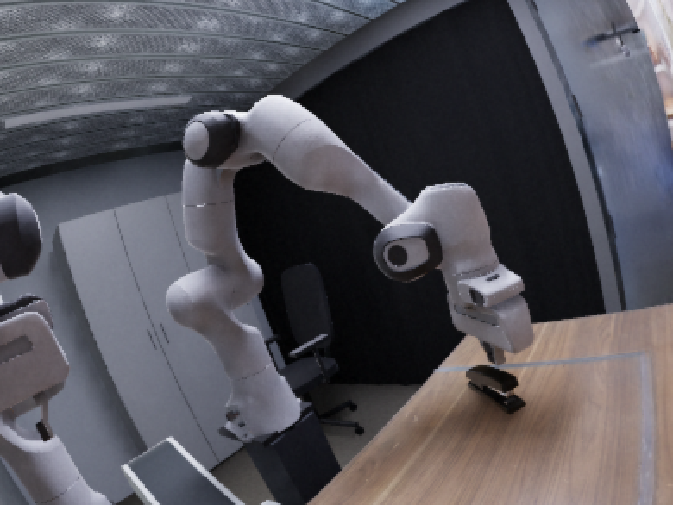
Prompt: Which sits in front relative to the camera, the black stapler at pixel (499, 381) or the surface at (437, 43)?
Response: The closer one is the black stapler at pixel (499, 381).

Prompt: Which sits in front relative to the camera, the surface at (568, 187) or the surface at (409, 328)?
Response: The closer one is the surface at (568, 187).

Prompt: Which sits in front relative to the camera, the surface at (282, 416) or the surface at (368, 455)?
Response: The closer one is the surface at (368, 455).

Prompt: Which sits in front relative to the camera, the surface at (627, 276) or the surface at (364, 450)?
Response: The closer one is the surface at (364, 450).

